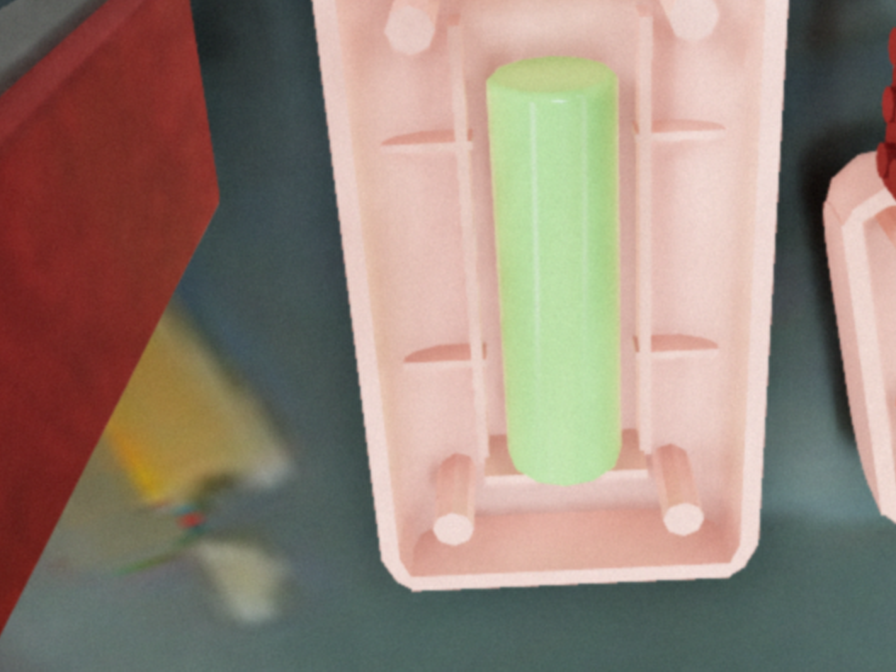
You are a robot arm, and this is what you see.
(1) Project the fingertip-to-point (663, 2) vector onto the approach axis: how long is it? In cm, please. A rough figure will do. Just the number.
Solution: 2
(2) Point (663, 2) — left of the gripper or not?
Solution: No
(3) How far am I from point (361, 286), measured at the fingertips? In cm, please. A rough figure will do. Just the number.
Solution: 4
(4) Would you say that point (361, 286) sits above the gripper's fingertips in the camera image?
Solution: No
